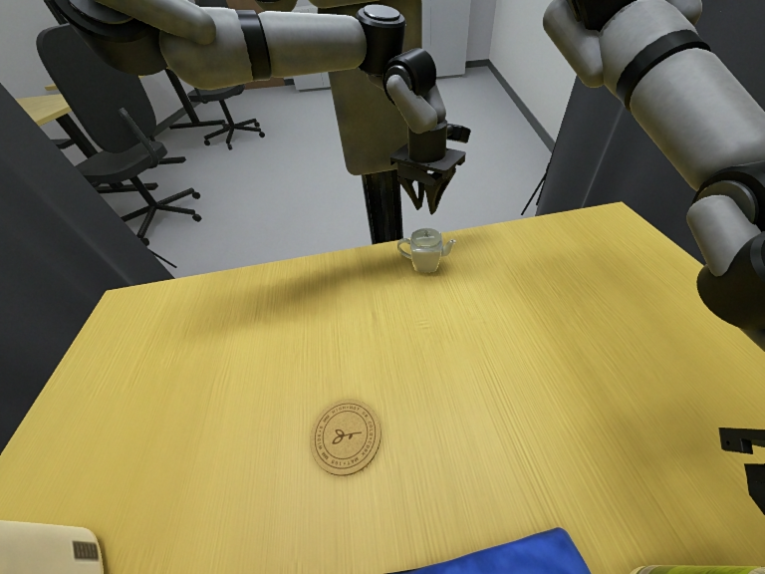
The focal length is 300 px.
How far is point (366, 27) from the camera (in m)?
0.37
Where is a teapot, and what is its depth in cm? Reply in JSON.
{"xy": [419, 257], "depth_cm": 58.6}
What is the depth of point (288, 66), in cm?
35.8
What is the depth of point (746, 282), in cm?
19.0
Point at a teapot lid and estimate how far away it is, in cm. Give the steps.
Pixel: (429, 234)
Edge pixels: (411, 237), (441, 237)
Size in pixels = 441 - 411 = 30 px
Physical size ≈ 5.6 cm
Distance = focal length · physical size / size in pixels = 300 · 5.6 / 30 = 56.0 cm
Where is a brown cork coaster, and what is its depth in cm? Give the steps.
Pixel: (356, 443)
Edge pixels: (321, 412), (370, 461)
Size in pixels = √((370 - 321)² + (461 - 412)²) = 69 px
Physical size ≈ 9.7 cm
Distance = focal length · physical size / size in pixels = 300 · 9.7 / 69 = 42.2 cm
